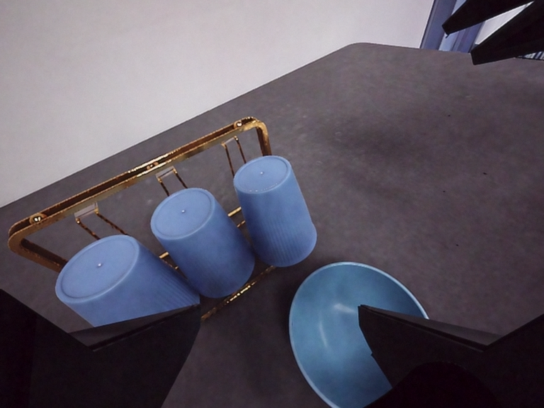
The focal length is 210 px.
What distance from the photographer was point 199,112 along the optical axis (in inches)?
25.75

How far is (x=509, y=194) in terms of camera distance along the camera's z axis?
0.305m

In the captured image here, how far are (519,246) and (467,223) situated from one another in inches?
2.12

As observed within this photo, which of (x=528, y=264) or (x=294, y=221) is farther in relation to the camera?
(x=528, y=264)

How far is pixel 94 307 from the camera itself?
0.143 m

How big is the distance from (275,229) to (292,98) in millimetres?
542

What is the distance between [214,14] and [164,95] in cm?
24.9

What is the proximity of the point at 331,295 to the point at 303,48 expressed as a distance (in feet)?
2.786

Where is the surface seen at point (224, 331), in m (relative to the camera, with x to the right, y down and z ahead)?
(-0.056, 0.152, 0.247)

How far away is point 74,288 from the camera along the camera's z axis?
0.146 m

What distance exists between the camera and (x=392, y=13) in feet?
3.066

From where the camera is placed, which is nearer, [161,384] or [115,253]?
[161,384]

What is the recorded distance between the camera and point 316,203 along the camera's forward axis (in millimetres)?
351

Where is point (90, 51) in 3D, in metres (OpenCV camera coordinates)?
(-0.391, -0.329, 0.447)

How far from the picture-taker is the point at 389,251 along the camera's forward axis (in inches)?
10.96

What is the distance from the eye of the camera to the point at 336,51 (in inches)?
32.48

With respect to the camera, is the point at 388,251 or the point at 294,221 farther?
the point at 388,251

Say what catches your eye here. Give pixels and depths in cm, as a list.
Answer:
- gold wire cup rack (224, 137): 20.0 cm
- blue cup (195, 227): 16.8 cm
